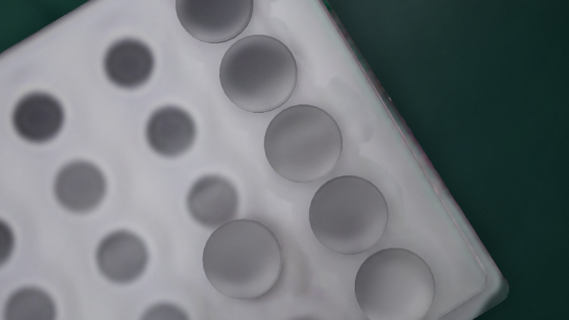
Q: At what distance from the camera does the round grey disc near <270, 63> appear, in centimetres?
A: Looks like 15.2 centimetres.
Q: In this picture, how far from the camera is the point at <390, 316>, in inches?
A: It's 5.8 inches away.
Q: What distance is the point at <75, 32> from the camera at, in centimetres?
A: Looks like 15.6 centimetres.
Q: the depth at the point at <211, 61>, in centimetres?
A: 15.5 centimetres from the camera.
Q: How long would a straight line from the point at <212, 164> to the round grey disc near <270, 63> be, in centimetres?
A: I'd say 3.0 centimetres.
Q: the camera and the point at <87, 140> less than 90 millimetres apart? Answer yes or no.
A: No.
